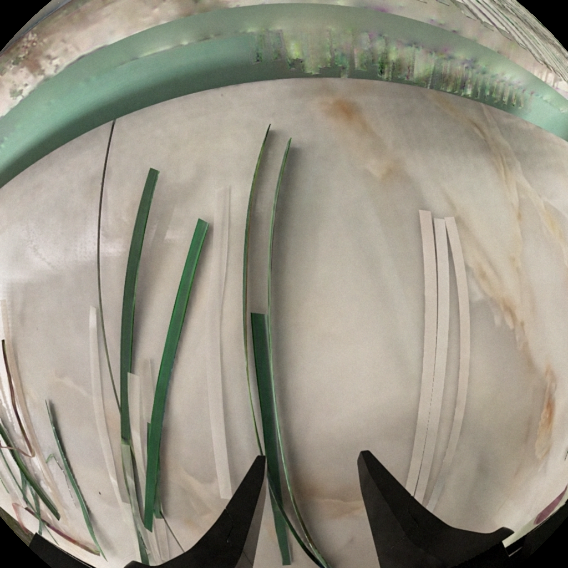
depth from camera for the white strip at (431, 307) ~5.7 inches
depth from camera for pixel (55, 435) ~5.4 inches
depth from camera for pixel (75, 399) ~5.6 inches
depth from camera for pixel (45, 313) ~5.8 inches
depth from camera for pixel (39, 424) ~5.5 inches
